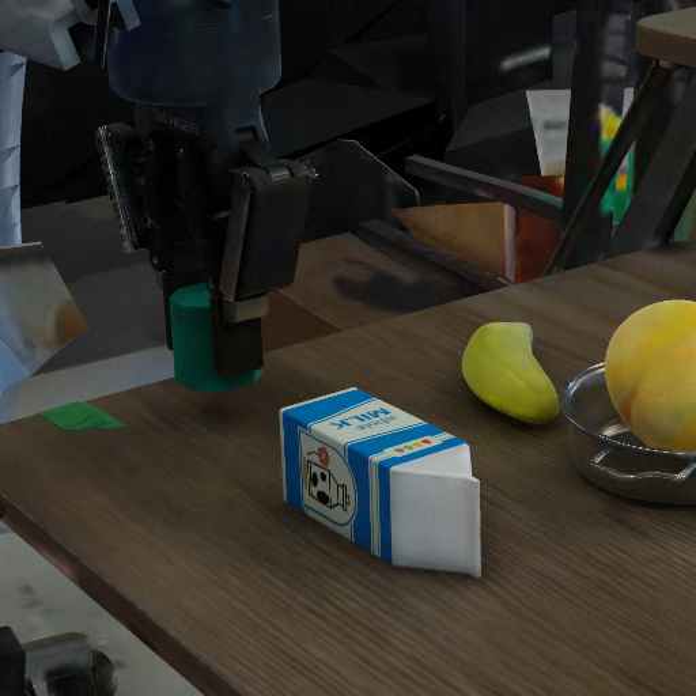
Query: What's the depth of point x=287, y=370 in this frame?
Result: It's about 0.96m away.
Query: What's the depth of point x=16, y=90 in this frame?
Result: It's about 1.54m away.
Query: What's the depth of point x=352, y=571 in this frame?
Result: It's about 0.76m away.
Query: What's the depth of point x=40, y=571 in this frame?
Result: It's about 2.28m away.
Query: What's the depth of point x=547, y=106 in this frame?
Result: It's about 2.75m away.
Query: What's the depth of point x=570, y=241 in this frame?
Result: It's about 1.08m away.
Query: Depth reading at point x=407, y=214?
Result: I'd say 2.40m.
